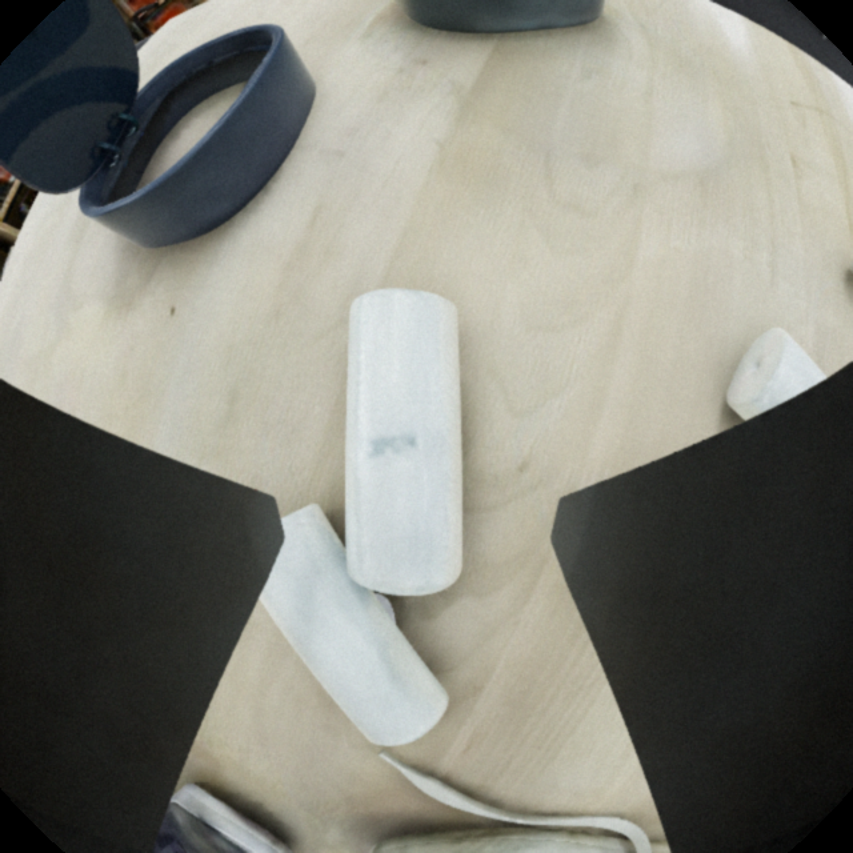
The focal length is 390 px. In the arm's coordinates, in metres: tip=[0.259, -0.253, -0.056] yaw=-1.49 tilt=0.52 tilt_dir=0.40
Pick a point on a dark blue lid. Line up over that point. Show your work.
Dark blue lid: at (101, 141)
Where the gripper would land: (431, 506)
Offset right in the image ≈ -0.186 m
Offset up in the image ≈ 0.184 m
Image right, in the arm's axes = (cos(yaw), sin(yaw)) = (cos(-1.49), sin(-1.49)) = (0.081, -0.997)
Image up, in the arm's axes = (-sin(yaw), cos(yaw)) = (0.997, 0.081)
Move = offset right × image right + offset up × image up = -0.186 × (0.081, -0.997) + 0.184 × (0.997, 0.081) = (0.168, 0.200) m
Target = tip + move = (0.259, -0.253) + (0.168, 0.200) = (0.427, -0.053) m
Length of the move = √(0.168² + 0.200²) = 0.261 m
Lined up before the move (within 0.02 m)? 0.261 ≥ 0.02, so no
